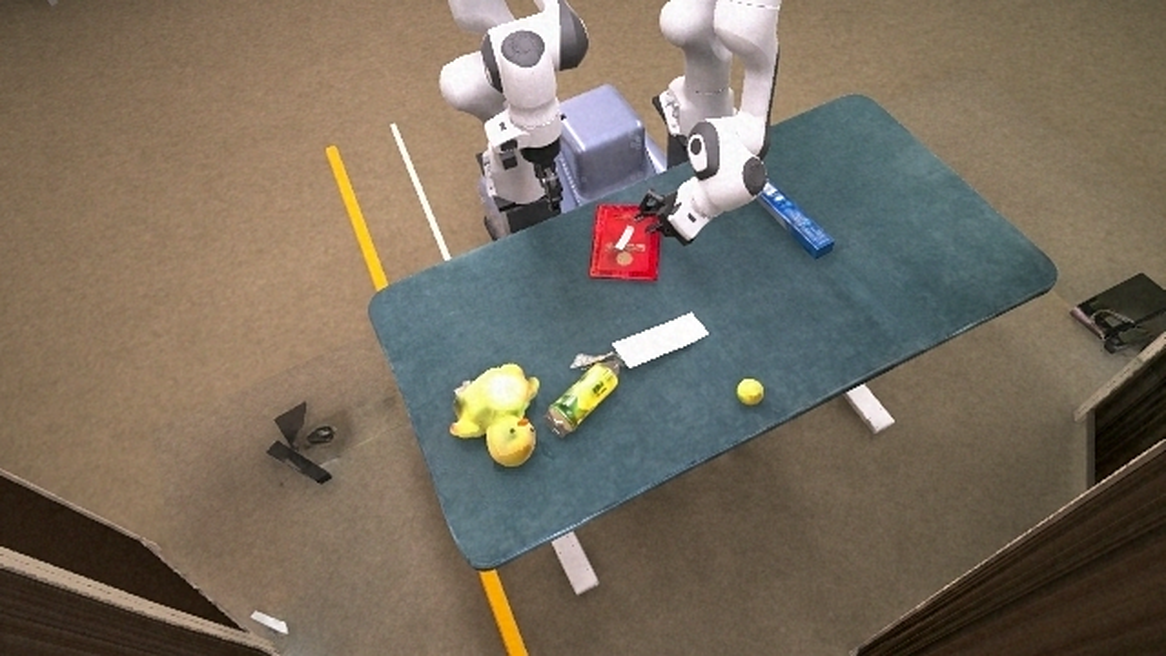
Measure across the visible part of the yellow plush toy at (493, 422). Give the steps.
True size: about 17.3 cm
Opposite edges: (491, 455), (497, 368)
Size in the image = sqrt((497 - 491)^2 + (455 - 368)^2) = 87 px
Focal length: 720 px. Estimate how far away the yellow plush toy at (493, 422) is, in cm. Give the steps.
Distance from the camera = focal length * true size / size in the image = 720 * 17.3 / 87 = 143.2 cm
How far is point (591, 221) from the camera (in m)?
1.758
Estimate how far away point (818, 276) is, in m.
1.619
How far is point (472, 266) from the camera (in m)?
1.713
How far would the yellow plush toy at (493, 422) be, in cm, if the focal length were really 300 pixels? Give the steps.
Distance from the camera = focal length * true size / size in the image = 300 * 17.3 / 87 = 59.7 cm
